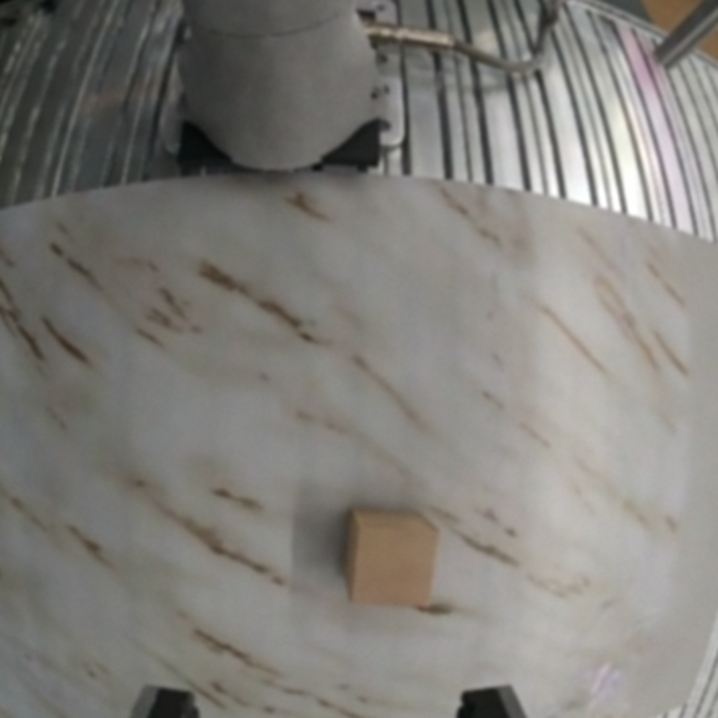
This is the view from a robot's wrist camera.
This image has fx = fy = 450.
Check whether the distance from the camera to the surface at <389, 553> is below 20 centimeters. (Y/N) N
Work out how far the surface at <407, 200> is from the surface at <538, 133>. Give it in centimetres. Number only. 17.8
the depth at the surface at <538, 133>, in centimetres? Number only. 40.6
Along the viewing direction, how far away is the surface at <407, 200>, in centimetres? Number only. 38.0
